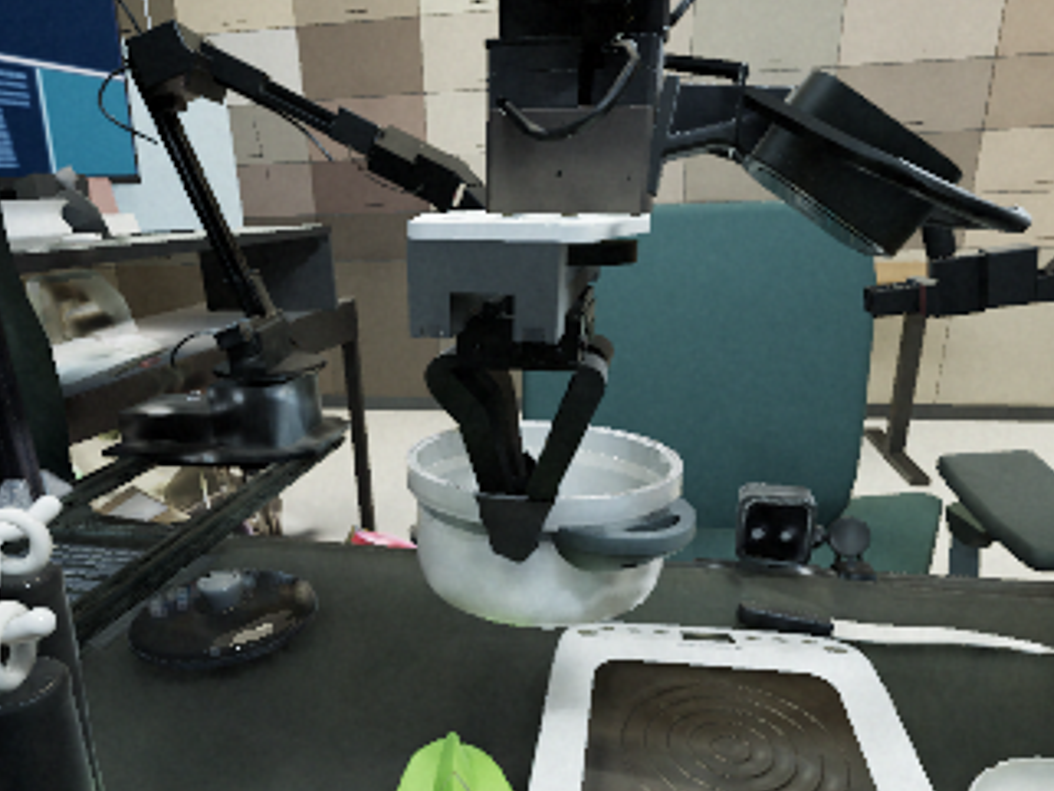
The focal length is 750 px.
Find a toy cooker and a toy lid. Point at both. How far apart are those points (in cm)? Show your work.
Toy cooker: pixel (645, 730), depth ≈ 32.6 cm
Toy lid: pixel (257, 605), depth ≈ 47.3 cm
Difference in the image plane ≈ 21.5 cm
Depth difference = 47.3 − 32.6 = 14.7 cm
Straight-line distance = √(difference in the image plane² + depth difference²) = √(21.5² + 14.7²) = 26.0 cm
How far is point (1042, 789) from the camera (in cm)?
32.8
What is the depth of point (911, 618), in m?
0.467
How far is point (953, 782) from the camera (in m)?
0.338
